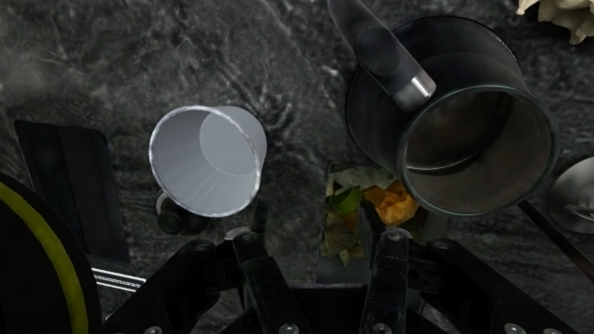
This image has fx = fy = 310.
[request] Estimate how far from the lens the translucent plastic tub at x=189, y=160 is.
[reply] about 36.8 cm
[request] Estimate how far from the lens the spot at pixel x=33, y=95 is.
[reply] about 40.7 cm
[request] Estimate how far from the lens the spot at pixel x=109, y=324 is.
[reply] about 9.2 cm
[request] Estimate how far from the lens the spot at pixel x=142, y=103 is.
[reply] about 38.1 cm
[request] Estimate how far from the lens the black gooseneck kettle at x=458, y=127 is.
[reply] about 29.4 cm
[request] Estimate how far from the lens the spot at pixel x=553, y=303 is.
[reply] about 37.9 cm
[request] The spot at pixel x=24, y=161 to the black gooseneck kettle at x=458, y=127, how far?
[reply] about 57.3 cm
